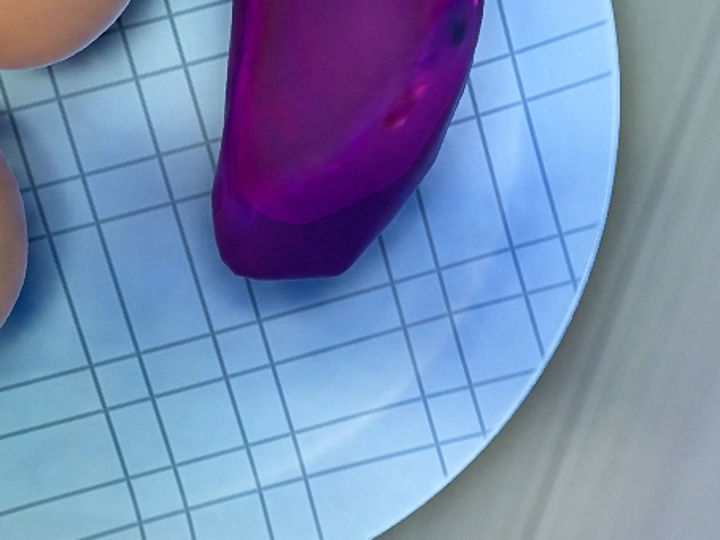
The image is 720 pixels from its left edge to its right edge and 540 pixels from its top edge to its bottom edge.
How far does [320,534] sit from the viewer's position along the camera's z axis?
22.2 centimetres

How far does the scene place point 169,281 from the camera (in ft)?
0.723

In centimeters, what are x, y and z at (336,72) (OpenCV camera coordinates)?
(-0.5, -3.9, 16.8)

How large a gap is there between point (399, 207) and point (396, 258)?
0.029 m

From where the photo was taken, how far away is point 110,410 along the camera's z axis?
0.224 meters

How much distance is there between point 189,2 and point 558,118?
0.096m

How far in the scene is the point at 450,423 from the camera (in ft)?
0.723

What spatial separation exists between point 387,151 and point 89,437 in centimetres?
11.1

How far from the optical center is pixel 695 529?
0.772ft

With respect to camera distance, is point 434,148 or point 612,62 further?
point 612,62

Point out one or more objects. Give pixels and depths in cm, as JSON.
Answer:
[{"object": "purple sweet potato", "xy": [379, 73], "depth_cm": 16.9}]

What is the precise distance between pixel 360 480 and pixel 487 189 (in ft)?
0.267

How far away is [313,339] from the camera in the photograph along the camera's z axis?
22.3 centimetres

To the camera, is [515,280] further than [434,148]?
Yes

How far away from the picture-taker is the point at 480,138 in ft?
0.714

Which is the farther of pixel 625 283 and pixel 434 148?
pixel 625 283

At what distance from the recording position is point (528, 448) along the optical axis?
0.232 m

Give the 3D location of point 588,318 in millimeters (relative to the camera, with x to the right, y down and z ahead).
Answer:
(61, 13, 228)
